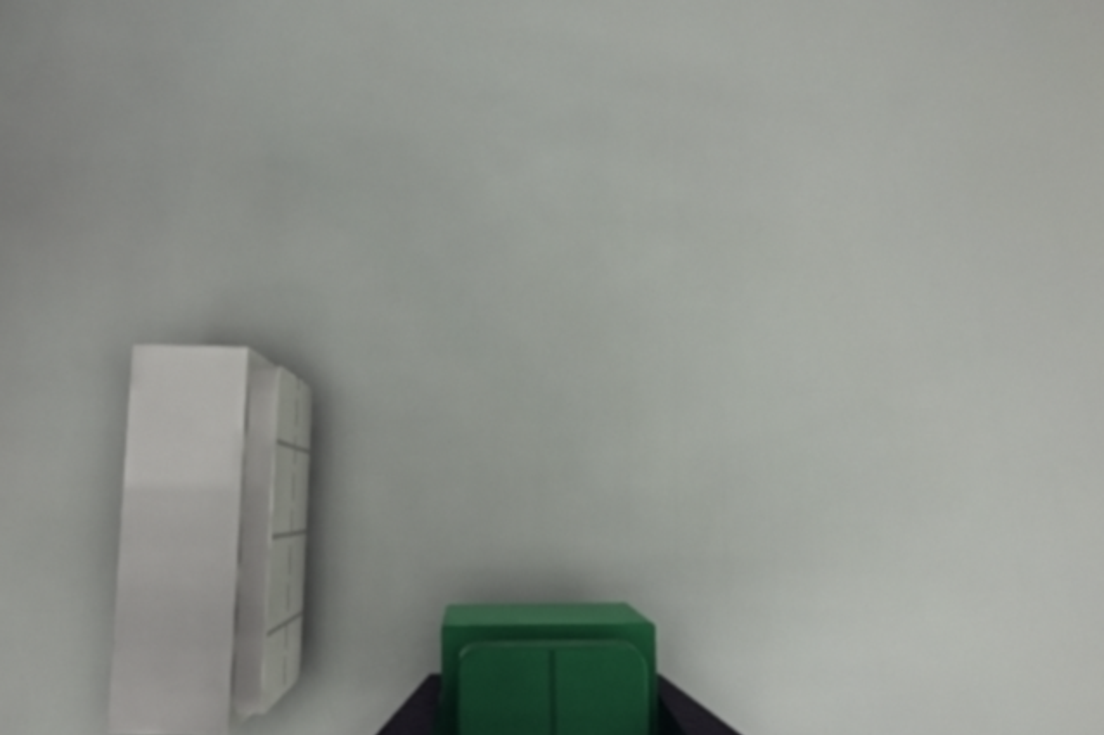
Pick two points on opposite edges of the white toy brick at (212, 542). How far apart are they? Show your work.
Real size ≈ 3.4 cm
Edge pixels: (119, 536), (304, 548)
Size in pixels = sqrt((304 - 119)^2 + (548 - 536)^2) = 185 px
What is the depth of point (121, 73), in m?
0.160
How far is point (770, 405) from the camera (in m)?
0.155
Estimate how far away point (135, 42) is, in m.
0.161
